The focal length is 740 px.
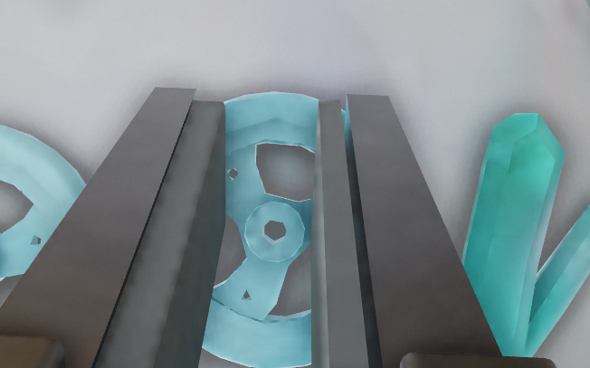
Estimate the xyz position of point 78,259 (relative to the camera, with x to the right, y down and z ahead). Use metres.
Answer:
(-0.013, 0.005, 0.046)

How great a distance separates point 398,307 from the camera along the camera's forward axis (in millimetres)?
43

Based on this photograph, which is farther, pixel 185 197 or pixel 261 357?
pixel 261 357

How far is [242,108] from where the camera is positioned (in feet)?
0.262

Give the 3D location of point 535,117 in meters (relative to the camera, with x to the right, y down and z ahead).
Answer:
(0.024, -0.007, 0.075)

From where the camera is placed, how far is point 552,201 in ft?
0.255

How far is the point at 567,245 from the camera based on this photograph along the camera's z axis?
0.267 ft

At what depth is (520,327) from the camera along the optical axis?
0.250ft

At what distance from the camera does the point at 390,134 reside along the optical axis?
0.065 meters

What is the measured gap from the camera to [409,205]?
0.175ft

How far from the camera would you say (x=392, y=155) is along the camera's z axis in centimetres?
6.1

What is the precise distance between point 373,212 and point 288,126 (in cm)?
3.0

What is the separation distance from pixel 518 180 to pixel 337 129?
0.023 metres

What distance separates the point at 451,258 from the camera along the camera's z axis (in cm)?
4.8

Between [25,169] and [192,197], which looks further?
[25,169]

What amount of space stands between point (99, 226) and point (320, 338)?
1.6cm

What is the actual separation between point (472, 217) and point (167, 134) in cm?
3.4

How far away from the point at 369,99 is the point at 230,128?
17 mm

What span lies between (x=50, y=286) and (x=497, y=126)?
50mm

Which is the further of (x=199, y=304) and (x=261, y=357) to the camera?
(x=261, y=357)

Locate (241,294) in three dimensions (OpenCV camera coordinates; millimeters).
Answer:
(-6, 12, 81)
